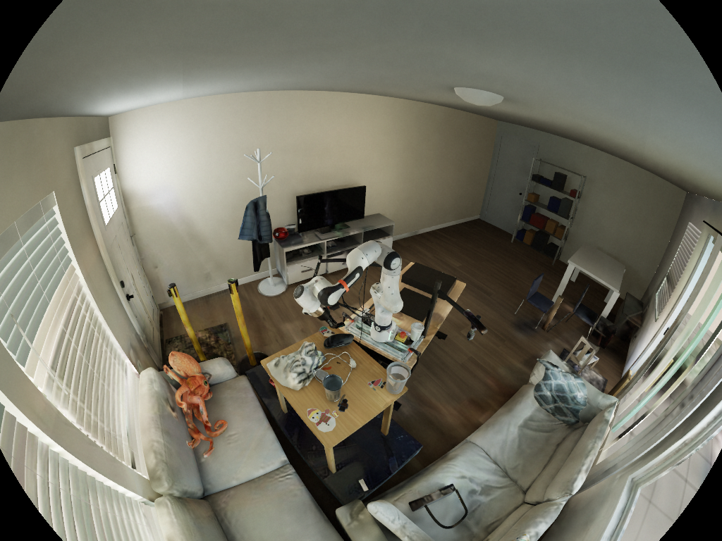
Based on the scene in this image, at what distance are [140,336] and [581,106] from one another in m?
3.385

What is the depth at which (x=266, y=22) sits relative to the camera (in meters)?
0.459

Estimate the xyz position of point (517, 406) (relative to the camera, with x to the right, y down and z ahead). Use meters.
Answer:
(1.238, 1.076, 1.764)

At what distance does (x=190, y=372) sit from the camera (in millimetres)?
1513

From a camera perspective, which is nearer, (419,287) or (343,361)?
(343,361)

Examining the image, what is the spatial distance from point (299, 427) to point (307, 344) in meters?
0.674

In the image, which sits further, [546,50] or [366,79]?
[366,79]

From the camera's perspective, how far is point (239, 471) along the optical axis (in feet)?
3.928

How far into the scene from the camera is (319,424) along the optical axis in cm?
108.7

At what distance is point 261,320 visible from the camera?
2.925 meters

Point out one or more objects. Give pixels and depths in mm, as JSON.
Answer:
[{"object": "yellow post", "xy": [242, 365], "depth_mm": 2333}, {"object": "lattice cushion", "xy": [563, 401], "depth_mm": 1536}, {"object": "plush octopus", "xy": [198, 381], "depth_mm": 1503}, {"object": "clear plastic container", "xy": [396, 373], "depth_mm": 1293}, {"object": "crumpled cloth", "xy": [286, 366], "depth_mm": 1263}]

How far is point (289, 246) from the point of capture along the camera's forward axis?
319.8 cm

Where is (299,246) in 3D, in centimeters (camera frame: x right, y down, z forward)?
(-73.5, -28.1, 324.3)

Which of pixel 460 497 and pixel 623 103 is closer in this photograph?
pixel 623 103

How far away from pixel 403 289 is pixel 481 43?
79.46 inches

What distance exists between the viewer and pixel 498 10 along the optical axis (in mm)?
300

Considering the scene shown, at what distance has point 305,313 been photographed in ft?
4.529

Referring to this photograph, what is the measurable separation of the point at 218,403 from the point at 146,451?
688 millimetres
